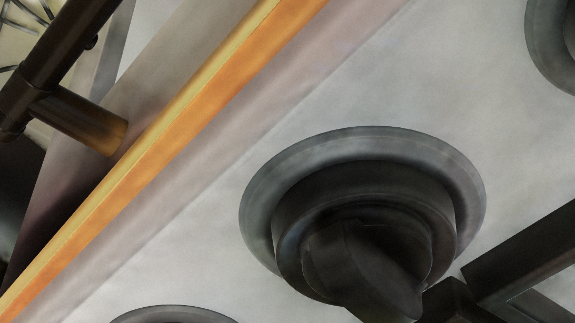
What is the depth value of the spot at (x=318, y=162) (cm)?
=> 15.4
How far from the stove knob near (x=356, y=229) is the spot at (x=380, y=145) (cm)?
=> 1.9
Which of the spot at (x=380, y=145) or the spot at (x=9, y=212) is the shorter distance from the camera?
=> spot at (x=380, y=145)
